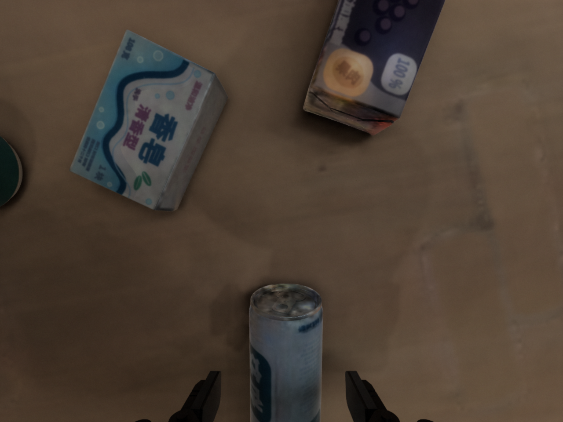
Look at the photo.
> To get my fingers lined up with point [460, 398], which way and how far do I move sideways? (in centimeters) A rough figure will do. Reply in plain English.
The sideways correction needed to align the end effector with point [460, 398] is 16 centimeters right.
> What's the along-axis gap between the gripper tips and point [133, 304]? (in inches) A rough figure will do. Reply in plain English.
Projected onto the approach axis, the distance from the fingertips to point [133, 304] comes to 1 inch.
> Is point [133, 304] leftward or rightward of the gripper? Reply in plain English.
For alignment with point [133, 304], the direction of travel is left.
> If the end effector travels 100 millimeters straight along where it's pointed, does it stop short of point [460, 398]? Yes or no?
no
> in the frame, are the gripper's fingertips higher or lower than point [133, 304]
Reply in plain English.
The gripper's fingertips are lower in the frame.
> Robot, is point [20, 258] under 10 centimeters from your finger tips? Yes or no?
no
